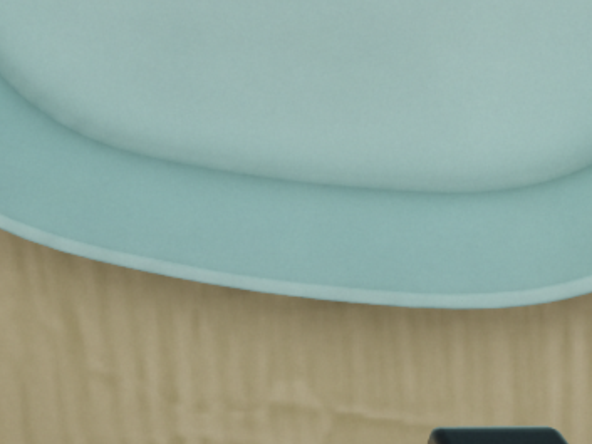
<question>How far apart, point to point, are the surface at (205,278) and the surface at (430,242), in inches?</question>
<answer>Straight line: 1.6 inches.</answer>
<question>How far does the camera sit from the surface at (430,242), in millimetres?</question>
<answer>The camera is 223 millimetres from the surface at (430,242).</answer>
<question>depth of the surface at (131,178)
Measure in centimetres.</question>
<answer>That's 23.9 centimetres.</answer>
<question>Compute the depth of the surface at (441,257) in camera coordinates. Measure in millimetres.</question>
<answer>About 219 millimetres from the camera.</answer>
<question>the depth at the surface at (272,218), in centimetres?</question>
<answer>Roughly 23.1 centimetres from the viewpoint.</answer>
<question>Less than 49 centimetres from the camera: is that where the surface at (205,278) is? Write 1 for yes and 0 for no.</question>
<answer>1</answer>
